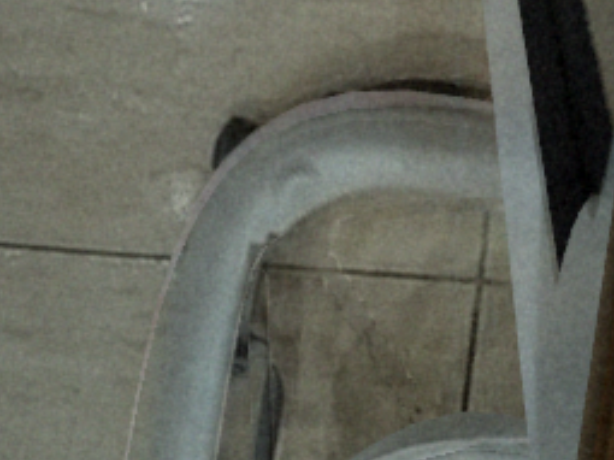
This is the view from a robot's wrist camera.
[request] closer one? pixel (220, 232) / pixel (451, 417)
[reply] Pixel (451, 417)
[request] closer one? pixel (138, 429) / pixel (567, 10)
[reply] Pixel (567, 10)
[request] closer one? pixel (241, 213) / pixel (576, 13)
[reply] Pixel (576, 13)
